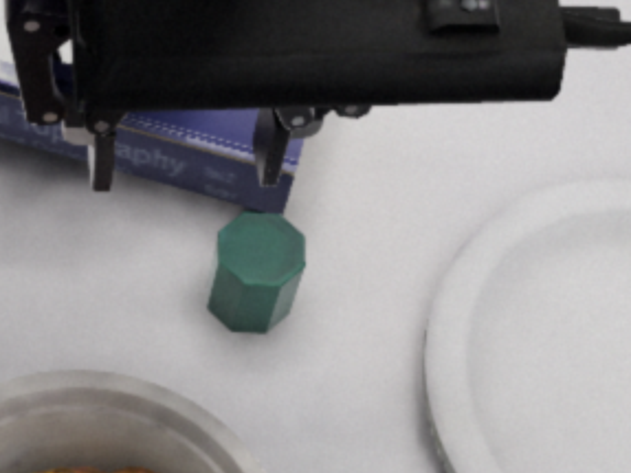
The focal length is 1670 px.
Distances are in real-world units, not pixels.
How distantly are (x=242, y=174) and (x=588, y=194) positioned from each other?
0.167 meters

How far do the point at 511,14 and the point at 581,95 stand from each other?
0.405m

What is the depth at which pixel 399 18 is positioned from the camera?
446 millimetres

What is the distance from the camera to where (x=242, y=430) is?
27.98 inches

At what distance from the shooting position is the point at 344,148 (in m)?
0.804

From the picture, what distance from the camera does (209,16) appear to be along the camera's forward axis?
1.422 feet

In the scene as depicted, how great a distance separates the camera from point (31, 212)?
750 mm

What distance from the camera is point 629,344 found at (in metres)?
0.770

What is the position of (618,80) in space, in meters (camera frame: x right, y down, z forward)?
(0.155, -0.080, 0.861)

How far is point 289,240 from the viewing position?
71.9cm

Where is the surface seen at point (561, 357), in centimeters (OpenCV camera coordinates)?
(11.0, 5.4, 75.9)

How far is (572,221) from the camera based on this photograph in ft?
2.584
